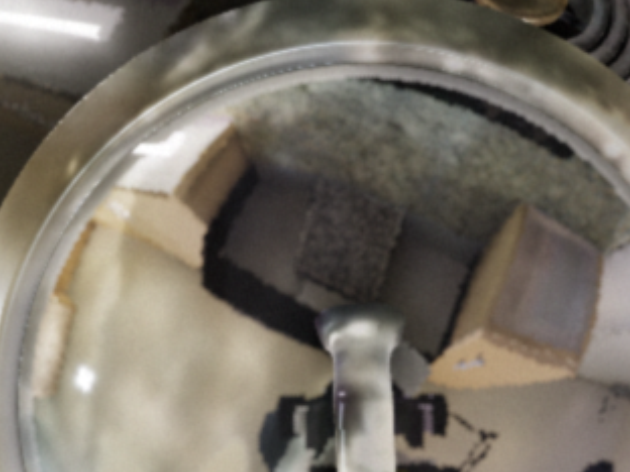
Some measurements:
Q1. Would the spot at pixel (489, 162) be more than 2 inches from the camera in this shot? True or false?
A1. True.

Q2. Judge whether the spot at pixel (91, 99) lies more than 13 inches away from the camera. True or false?
A2. False.

Q3. Depth of the spot at pixel (568, 376) from the viewer, in inches? No need to be exact.
A3. 4

Q4. What distance is the spot at pixel (463, 49) from the camera at, in inches? No need to be exact.
A4. 6

Q5. I need the actual distance from the spot at pixel (95, 299) to the spot at pixel (489, 162), not the on-screen one. In inches, please. No need to be exact.
A5. 5

Q6. What distance is the spot at pixel (532, 212) from the camera at, in inches? No need to be exact.
A6. 5

Q7. Give me the depth of the spot at pixel (95, 299). In inches, please. No need to be exact.
A7. 5

Q8. Give me the range from the camera to the spot at pixel (392, 103). In inches, please. No need to be exact.
A8. 6

